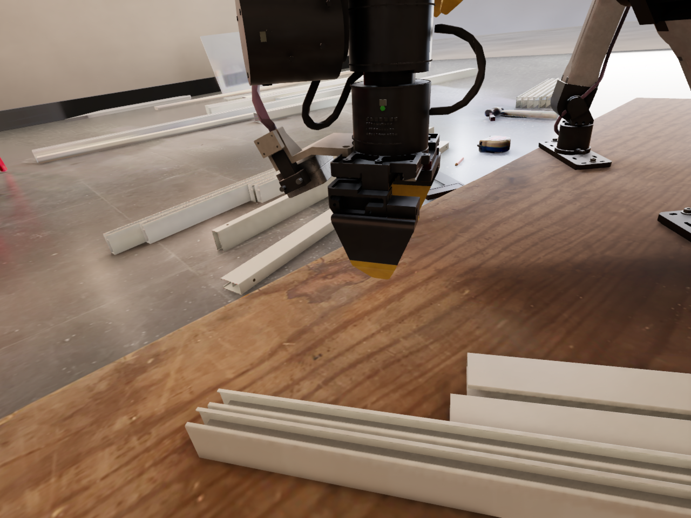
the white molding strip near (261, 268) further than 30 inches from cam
no
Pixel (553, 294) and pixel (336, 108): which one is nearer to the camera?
pixel (336, 108)
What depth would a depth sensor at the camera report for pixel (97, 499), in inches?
11.7 inches
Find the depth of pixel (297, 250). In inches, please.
25.6 inches
